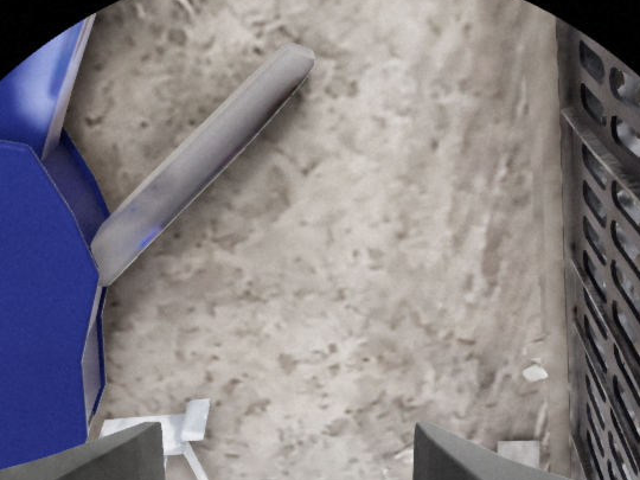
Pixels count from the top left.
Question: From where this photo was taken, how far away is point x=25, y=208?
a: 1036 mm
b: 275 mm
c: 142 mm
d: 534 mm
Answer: b

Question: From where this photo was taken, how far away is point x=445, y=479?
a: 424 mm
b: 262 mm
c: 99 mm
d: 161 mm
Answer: c

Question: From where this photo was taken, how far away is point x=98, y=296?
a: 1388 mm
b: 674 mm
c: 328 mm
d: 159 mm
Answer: c

